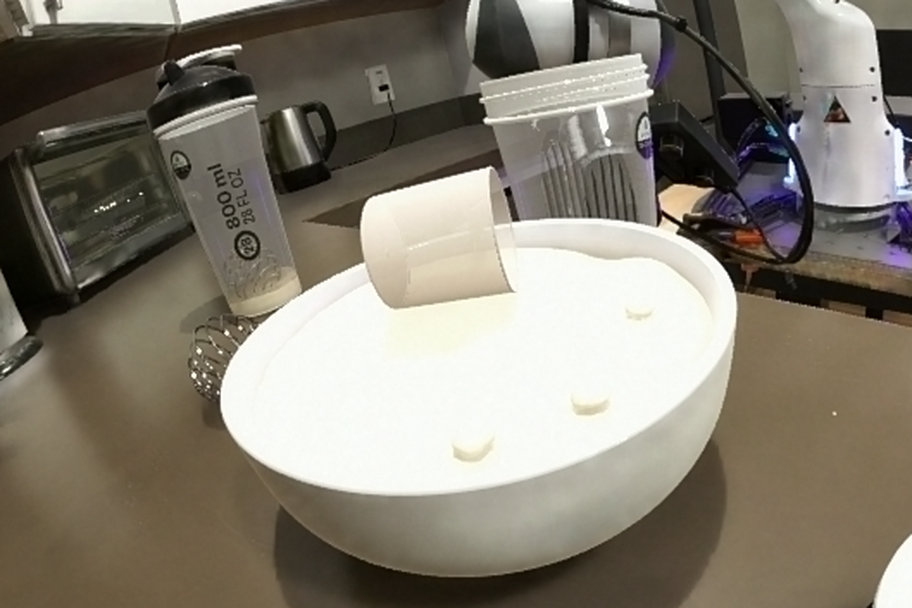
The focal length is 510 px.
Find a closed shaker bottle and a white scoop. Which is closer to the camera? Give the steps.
Closed shaker bottle: at (211, 157), depth ≈ 36.2 cm
White scoop: at (457, 228), depth ≈ 16.5 cm
Depths: 16.5 < 36.2
Closer: white scoop
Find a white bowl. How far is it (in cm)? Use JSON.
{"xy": [604, 488], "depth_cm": 9.1}
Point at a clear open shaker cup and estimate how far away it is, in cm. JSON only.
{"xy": [554, 136], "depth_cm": 22.4}
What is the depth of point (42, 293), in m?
0.67
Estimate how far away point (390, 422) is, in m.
0.14
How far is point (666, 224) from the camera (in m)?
0.68
